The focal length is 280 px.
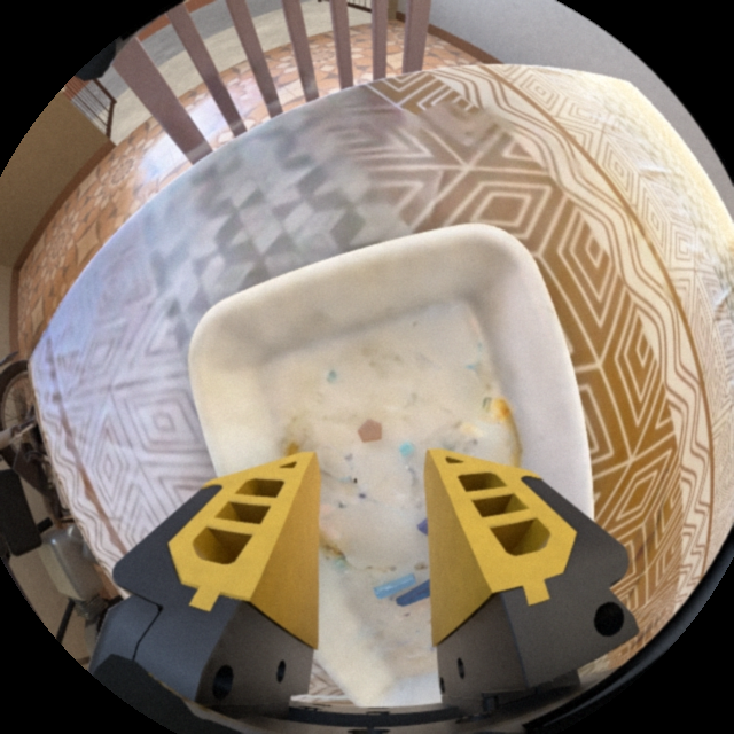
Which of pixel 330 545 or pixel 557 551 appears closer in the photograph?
pixel 557 551

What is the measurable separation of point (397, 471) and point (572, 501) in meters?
0.084

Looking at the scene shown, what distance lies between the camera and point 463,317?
119 mm

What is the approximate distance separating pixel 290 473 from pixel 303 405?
1.94 inches

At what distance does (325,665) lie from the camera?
0.288 ft

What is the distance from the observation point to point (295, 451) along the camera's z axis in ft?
0.384

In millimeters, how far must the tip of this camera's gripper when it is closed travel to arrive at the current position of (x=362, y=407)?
30

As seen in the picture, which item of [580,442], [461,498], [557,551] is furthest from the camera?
[580,442]

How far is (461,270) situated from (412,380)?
5.1 centimetres

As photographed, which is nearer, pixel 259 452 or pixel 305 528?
pixel 305 528

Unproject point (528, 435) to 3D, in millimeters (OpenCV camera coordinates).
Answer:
(72, 30, 111)

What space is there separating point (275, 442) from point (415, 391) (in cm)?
6.4

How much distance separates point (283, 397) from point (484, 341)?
0.298 ft

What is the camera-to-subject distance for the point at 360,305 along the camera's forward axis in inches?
4.46

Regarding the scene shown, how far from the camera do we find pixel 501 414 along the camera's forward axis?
0.116m

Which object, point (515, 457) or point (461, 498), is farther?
point (515, 457)

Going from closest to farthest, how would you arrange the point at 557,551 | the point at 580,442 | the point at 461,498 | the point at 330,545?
1. the point at 557,551
2. the point at 461,498
3. the point at 580,442
4. the point at 330,545

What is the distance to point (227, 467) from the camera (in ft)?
0.320

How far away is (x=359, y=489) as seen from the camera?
0.116 metres

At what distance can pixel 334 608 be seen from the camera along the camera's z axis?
0.106 meters

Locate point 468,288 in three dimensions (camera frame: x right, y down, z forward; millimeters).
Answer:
(44, -34, 116)

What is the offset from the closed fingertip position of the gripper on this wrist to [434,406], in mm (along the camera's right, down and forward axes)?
(27, -14, 26)

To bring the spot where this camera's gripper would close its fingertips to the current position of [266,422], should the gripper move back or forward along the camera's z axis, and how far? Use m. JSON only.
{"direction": "forward", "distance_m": 0.025}

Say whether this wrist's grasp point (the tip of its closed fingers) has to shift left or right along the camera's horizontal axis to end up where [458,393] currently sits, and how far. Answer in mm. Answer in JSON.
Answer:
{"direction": "right", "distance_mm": 37}

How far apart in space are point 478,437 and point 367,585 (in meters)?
0.091

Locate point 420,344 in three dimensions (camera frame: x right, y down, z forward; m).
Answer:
(0.022, -0.009, 0.118)

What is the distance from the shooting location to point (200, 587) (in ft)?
0.092
